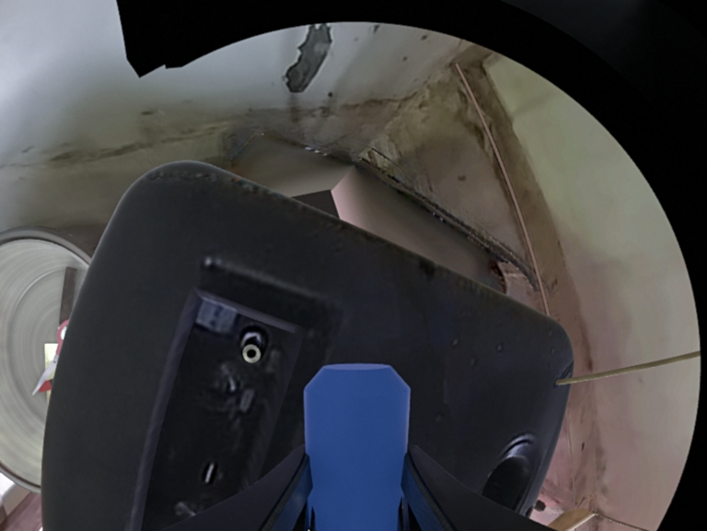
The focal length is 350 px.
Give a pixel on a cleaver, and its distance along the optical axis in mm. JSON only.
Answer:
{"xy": [69, 295], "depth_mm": 506}

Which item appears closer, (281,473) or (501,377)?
(281,473)

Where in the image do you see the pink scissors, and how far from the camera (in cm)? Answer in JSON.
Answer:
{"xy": [52, 366], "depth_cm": 47.4}

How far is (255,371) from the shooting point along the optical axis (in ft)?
0.47

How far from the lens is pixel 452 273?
0.17 metres

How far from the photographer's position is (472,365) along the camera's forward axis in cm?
16.5

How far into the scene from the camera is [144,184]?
0.12 meters

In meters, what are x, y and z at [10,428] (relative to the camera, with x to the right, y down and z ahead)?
(-0.630, 0.298, 0.369)

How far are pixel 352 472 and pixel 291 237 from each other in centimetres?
9.5

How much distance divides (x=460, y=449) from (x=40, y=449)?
0.72 metres

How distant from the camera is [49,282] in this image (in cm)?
50.4

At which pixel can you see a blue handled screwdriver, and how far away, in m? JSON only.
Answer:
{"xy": [355, 438], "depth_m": 0.075}

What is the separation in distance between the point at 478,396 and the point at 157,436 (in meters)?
0.15

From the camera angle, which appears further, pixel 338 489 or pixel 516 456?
pixel 516 456

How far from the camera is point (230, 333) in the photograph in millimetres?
144

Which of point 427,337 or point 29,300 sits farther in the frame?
point 29,300

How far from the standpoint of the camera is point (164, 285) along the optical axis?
12.1cm

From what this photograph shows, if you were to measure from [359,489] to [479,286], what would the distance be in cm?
13.2

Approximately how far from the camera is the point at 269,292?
0.444 ft

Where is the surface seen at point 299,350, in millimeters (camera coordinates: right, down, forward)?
(-22, 34, 136)
